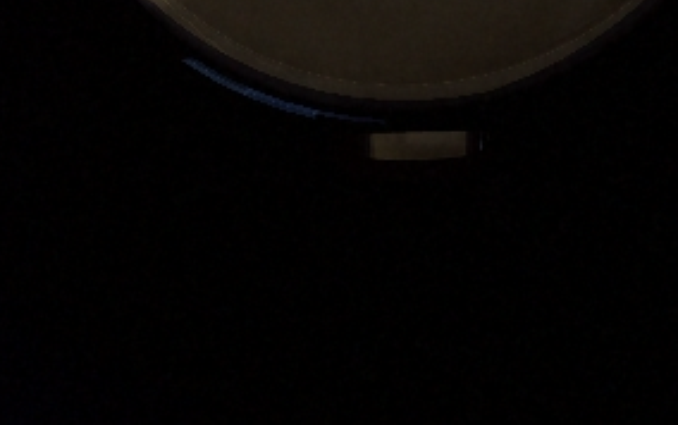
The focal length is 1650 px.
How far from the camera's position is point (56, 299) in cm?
10.2

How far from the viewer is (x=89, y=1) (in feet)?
0.51

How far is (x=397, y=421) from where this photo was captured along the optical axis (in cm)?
10.1

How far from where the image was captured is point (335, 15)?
15.8 centimetres

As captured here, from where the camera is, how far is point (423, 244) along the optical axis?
130 millimetres

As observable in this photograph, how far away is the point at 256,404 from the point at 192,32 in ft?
0.21

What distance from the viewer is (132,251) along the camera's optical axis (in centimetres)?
11.4

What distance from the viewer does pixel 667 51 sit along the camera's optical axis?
153 mm

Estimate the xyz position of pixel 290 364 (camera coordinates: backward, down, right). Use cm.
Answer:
(-10.7, 1.0, -0.3)

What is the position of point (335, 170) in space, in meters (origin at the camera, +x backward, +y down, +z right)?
(-0.148, -0.004, 0.000)

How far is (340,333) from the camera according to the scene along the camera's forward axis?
113 millimetres

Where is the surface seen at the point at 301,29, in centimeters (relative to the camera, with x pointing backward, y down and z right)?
(-15.9, -1.7, -0.4)

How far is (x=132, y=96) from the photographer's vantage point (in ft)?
0.47
